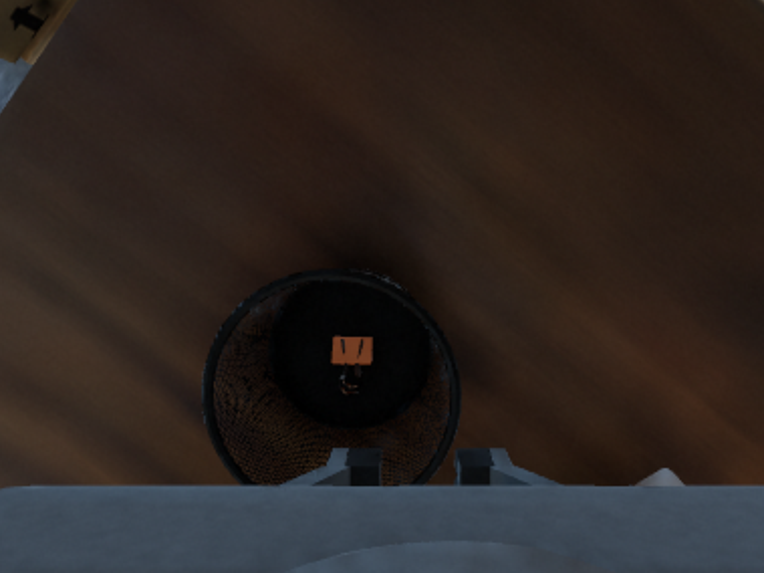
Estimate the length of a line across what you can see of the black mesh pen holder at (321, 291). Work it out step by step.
Real size: about 9.0 cm
Edge pixels: (203, 377), (459, 377)
Size in pixels = 459 - 203 = 256 px
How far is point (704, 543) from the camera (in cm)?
11.5
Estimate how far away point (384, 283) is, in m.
0.221
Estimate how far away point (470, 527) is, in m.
0.121
